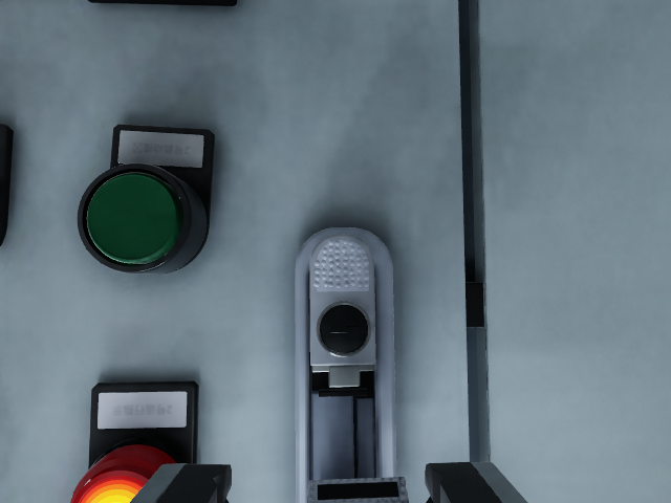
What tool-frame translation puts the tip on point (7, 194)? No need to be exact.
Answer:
10 cm to the left; 8 cm up; 3 cm forward
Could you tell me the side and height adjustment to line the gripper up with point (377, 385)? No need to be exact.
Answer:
1 cm to the right; 2 cm up
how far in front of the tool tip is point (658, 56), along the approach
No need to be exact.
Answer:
About 3 cm
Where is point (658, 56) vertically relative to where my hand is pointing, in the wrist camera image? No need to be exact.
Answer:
13 cm up
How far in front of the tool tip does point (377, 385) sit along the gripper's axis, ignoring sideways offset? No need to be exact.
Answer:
About 2 cm
